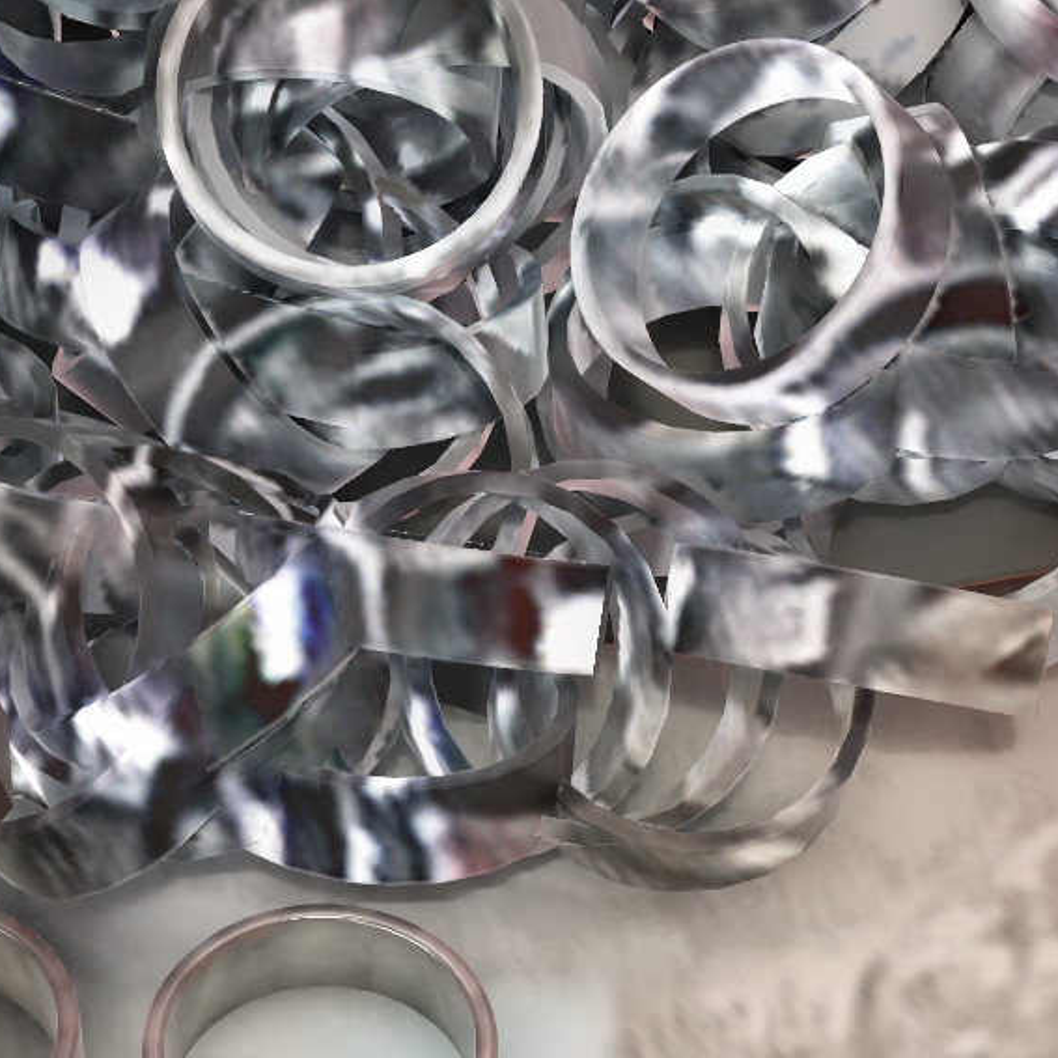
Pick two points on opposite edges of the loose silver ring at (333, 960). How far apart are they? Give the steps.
Actual size: about 3.4 cm
Edge pixels: (164, 980), (479, 980)
Size in pixels = 479 - 164 = 315 px
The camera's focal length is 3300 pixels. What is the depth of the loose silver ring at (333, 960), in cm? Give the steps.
Depth = focal length * actual size / size in pixels = 3300 * 3.4 / 315 = 35.6 cm
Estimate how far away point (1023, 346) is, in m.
0.396
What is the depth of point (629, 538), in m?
0.392
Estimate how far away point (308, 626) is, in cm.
36.1
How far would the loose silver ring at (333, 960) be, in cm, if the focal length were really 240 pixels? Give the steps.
Depth = focal length * actual size / size in pixels = 240 * 3.4 / 315 = 2.6 cm
